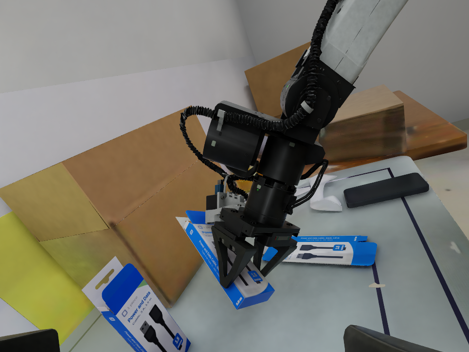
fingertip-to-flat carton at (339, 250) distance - 448 mm
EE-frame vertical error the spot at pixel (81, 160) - up: 85 mm
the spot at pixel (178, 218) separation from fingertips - 380 mm
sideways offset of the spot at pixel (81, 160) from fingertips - left: 257 mm
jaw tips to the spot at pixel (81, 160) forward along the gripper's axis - 358 mm
